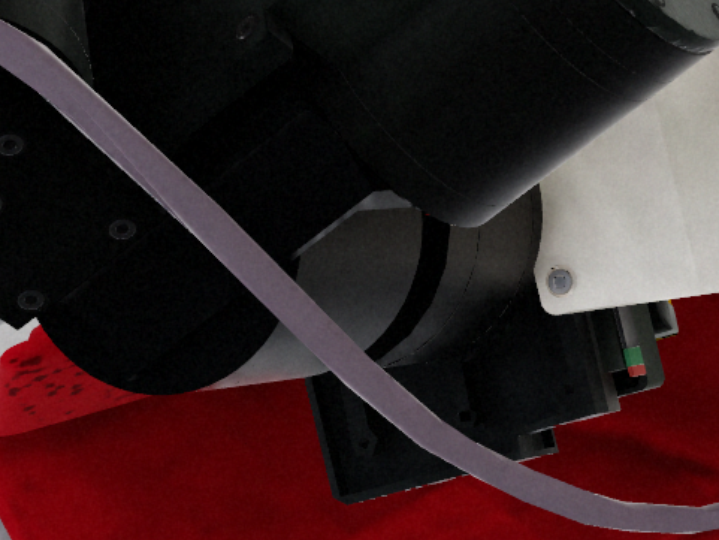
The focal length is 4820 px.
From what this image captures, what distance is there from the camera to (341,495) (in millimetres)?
942

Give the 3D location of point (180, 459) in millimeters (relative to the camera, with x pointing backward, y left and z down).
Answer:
(-1101, 41, 43)

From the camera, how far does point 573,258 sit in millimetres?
911

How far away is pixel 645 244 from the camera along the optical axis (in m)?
0.91

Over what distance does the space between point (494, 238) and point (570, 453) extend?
20.8 centimetres

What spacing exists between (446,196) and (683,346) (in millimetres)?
303

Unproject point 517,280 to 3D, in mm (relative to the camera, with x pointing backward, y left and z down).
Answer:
(-912, -30, 2)

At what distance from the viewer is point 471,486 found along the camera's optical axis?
3.583 feet

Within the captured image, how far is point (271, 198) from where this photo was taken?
82.4 cm

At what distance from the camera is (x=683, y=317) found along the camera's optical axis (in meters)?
1.13

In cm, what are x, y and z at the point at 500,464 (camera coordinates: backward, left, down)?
(-82.0, -2.4, 3.3)

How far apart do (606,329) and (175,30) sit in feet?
0.46

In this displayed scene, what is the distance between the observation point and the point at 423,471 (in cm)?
93.7

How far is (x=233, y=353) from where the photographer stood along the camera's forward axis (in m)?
0.83

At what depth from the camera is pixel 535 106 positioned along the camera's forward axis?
0.81 m

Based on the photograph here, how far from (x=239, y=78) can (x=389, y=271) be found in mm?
69
